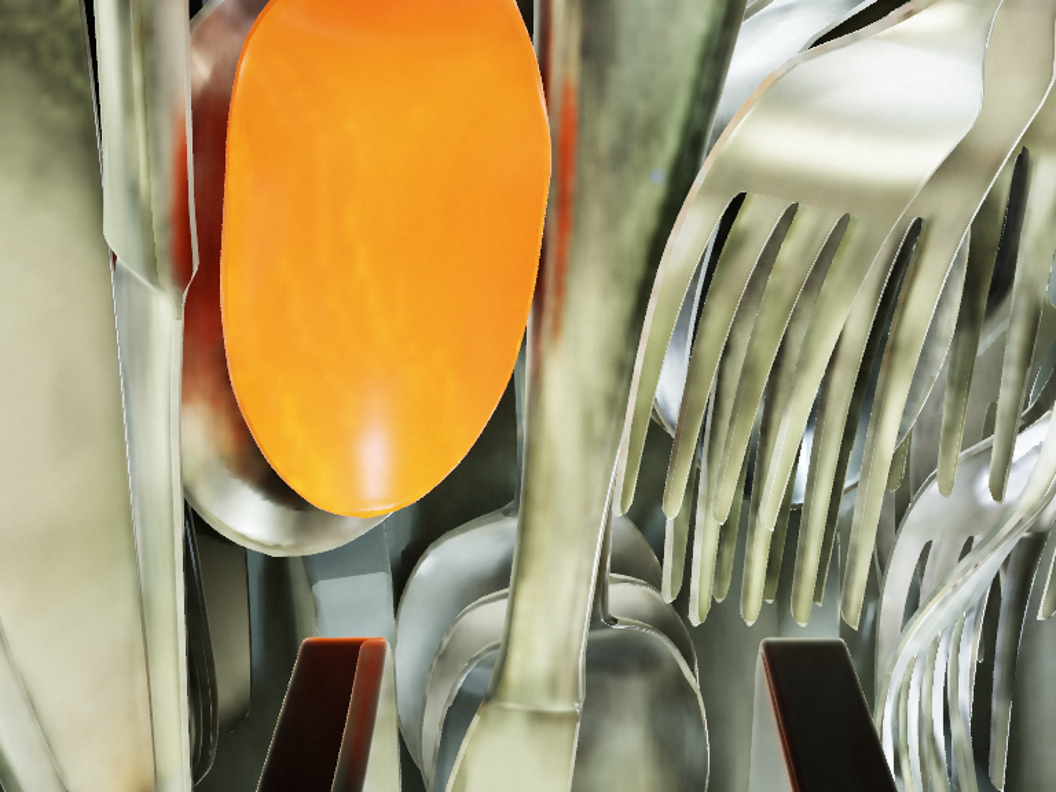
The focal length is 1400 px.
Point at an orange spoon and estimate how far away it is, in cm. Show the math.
Pixel: (388, 183)
Edges: (221, 248), (538, 264)
Size in pixels = sqrt((538 - 221)^2 + (264 - 248)^2) = 317 px
Actual size ≈ 3.2 cm
Distance = focal length * actual size / size in pixels = 1400 * 3.2 / 317 = 14.1 cm
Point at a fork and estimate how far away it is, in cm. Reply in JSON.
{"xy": [964, 601], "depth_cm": 21.5}
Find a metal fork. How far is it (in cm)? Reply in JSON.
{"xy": [809, 121], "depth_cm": 14.0}
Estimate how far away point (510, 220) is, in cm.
14.3
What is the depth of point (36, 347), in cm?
14.7
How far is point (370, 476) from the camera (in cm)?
15.1
